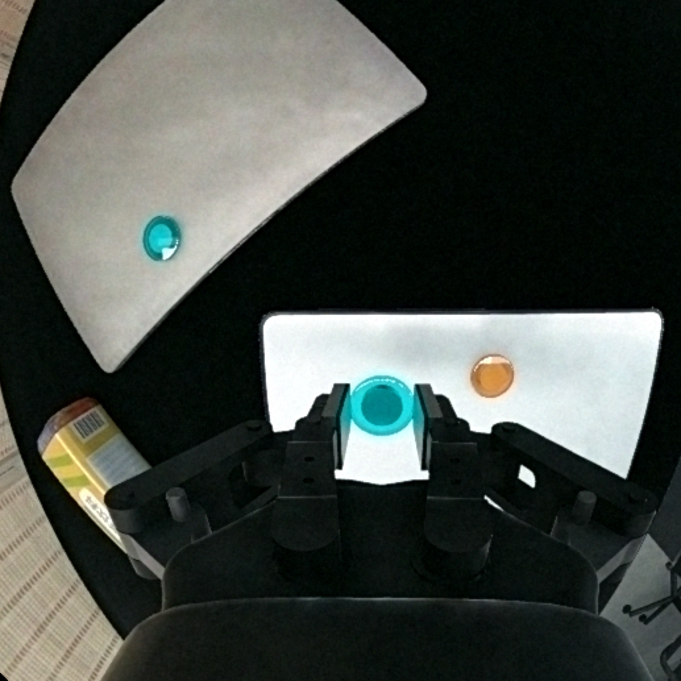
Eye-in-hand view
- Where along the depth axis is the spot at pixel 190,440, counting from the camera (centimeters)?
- about 26.3 centimeters
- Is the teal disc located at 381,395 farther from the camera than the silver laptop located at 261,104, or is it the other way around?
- the silver laptop
